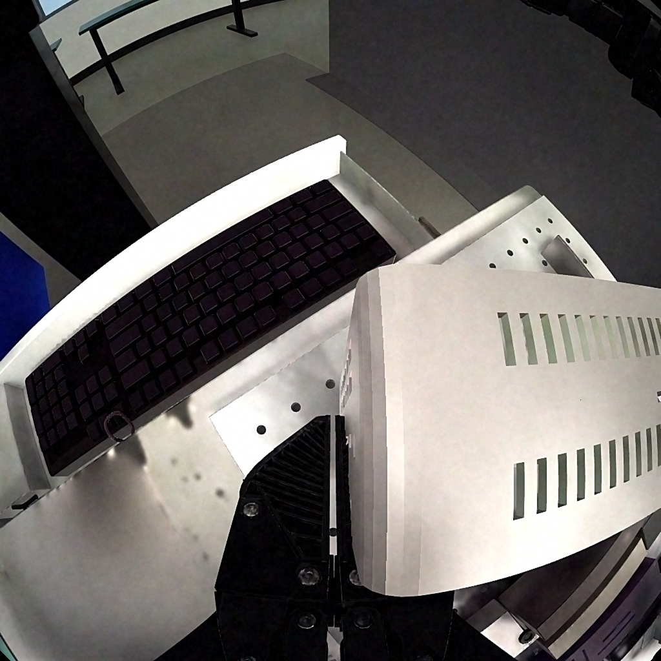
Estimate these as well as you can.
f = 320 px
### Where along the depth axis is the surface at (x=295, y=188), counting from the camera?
About 34.7 centimetres

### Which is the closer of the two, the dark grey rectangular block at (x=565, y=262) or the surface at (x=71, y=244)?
The dark grey rectangular block at (x=565, y=262)

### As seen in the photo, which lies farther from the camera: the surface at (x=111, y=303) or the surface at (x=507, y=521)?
The surface at (x=111, y=303)

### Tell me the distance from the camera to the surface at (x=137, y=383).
About 25.1 centimetres

